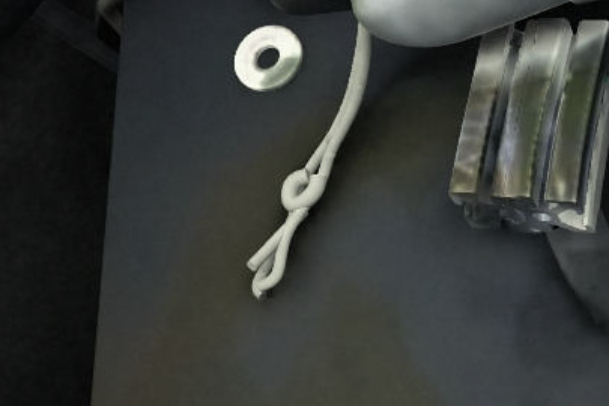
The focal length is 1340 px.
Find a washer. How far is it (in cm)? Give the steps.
Location: (248, 72)
Endpoints: (243, 83), (293, 33)
Apparent size = √((293 − 243)² + (83 − 33)²) = 71 px
Actual size ≈ 1.9 cm
Distance from the camera = focal length × actual size / apparent size = 1340 × 1.9 / 71 = 35.9 cm
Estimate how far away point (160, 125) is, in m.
0.37
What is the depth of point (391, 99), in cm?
35.5
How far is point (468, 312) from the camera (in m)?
0.33
